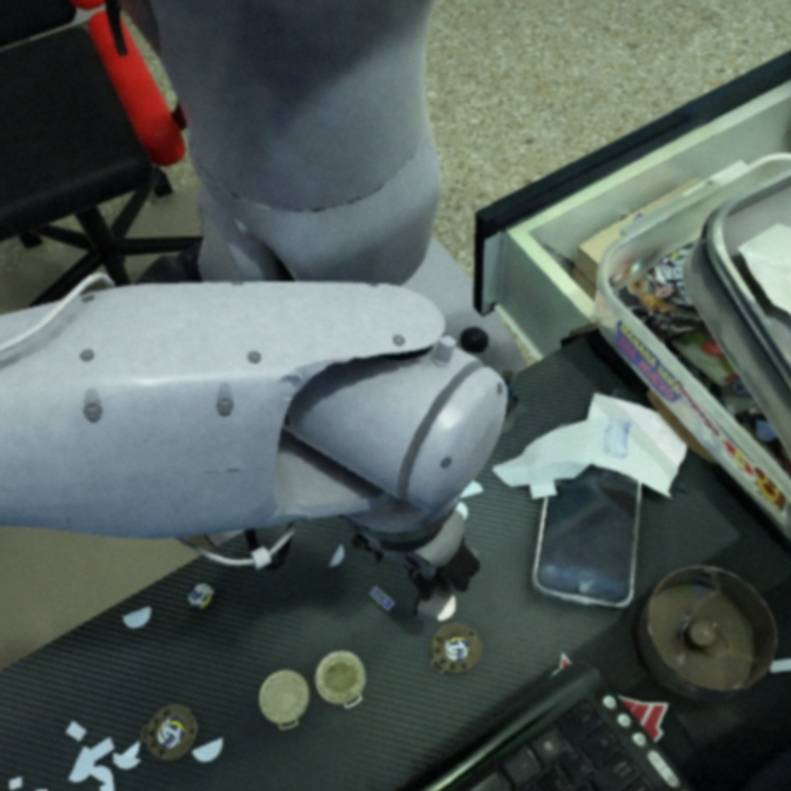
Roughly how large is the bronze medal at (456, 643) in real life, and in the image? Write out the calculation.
Actual size ~ 3.7 cm
Endpoints: (456, 622), (456, 674)
Size in pixels = 674 - 622 = 52 px
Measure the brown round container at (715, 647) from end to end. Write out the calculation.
Actual size ~ 9.2 cm
Endpoints: (679, 693), (737, 577)
Size in pixels = sqrt((737 - 679)**2 + (693 - 577)**2) = 130 px
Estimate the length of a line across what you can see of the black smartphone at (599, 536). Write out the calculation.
Actual size ~ 7.4 cm
Endpoints: (539, 528), (635, 542)
Size in pixels = sqrt((635 - 539)**2 + (542 - 528)**2) = 97 px
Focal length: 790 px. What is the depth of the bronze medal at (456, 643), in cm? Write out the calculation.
Distance = focal length * actual size / size in pixels = 790 * 3.7 / 52 = 56.2 cm
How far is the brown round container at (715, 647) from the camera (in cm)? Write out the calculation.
Distance = focal length * actual size / size in pixels = 790 * 9.2 / 130 = 55.9 cm
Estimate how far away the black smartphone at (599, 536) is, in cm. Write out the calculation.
Distance = focal length * actual size / size in pixels = 790 * 7.4 / 97 = 60.3 cm
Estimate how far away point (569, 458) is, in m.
0.643
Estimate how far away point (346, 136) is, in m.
0.633
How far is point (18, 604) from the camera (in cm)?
148.0
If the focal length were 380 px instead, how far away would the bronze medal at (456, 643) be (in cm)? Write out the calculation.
Distance = focal length * actual size / size in pixels = 380 * 3.7 / 52 = 27.0 cm
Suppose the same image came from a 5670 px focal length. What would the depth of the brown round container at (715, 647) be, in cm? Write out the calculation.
Distance = focal length * actual size / size in pixels = 5670 * 9.2 / 130 = 401.3 cm
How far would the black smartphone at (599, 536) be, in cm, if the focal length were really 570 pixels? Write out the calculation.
Distance = focal length * actual size / size in pixels = 570 * 7.4 / 97 = 43.5 cm
